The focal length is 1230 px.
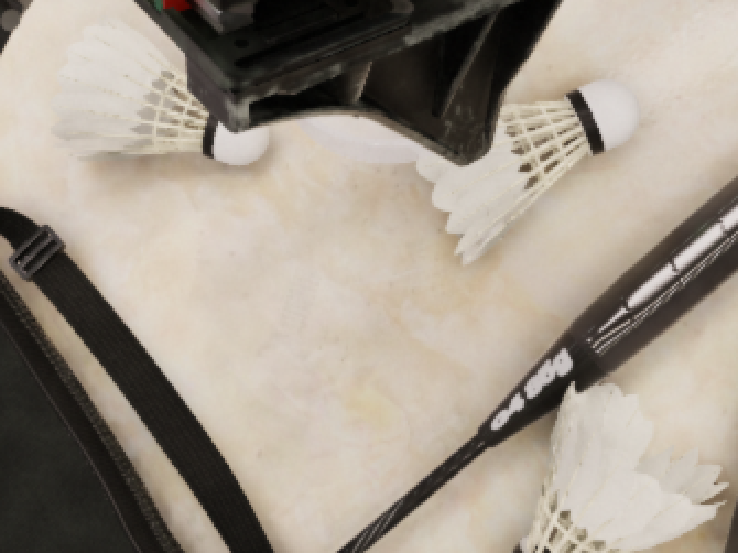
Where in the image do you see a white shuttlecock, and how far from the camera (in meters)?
(591, 463), 0.427 meters

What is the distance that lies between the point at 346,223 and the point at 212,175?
69 millimetres

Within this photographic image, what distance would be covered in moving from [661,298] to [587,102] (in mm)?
79

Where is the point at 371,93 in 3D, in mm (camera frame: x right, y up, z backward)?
(0, 48, -324)

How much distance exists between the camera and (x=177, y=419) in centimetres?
53.9

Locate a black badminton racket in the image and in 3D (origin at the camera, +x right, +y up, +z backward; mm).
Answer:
(670, 289), at (107, -4, -445)

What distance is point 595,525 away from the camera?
0.435 meters

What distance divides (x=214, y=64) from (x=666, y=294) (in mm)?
232

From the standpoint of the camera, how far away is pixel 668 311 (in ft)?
1.466

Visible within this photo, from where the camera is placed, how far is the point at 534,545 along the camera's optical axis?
461 mm

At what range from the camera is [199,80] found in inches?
10.94

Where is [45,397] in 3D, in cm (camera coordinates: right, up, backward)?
(-14.1, -5.3, -53.8)

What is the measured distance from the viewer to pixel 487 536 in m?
0.493

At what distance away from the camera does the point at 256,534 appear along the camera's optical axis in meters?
0.520

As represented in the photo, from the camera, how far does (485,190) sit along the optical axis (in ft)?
1.496
